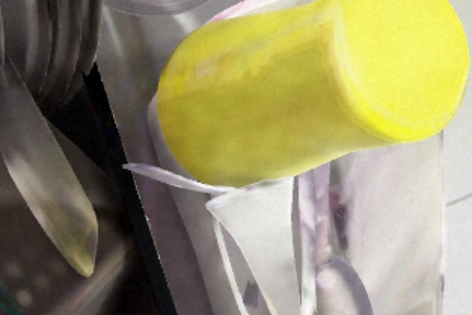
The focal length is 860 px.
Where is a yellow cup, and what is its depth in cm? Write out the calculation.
Location: (263, 82)
Endpoints: (292, 7), (334, 158)
Apparent size = sqrt((334 - 292)**2 + (158 - 7)**2) = 157 px
Actual size ~ 5.9 cm
Distance from the camera = focal length * actual size / apparent size = 860 * 5.9 / 157 = 32.3 cm
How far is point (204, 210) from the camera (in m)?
0.40
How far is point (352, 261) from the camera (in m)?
0.52
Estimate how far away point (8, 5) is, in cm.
37.4
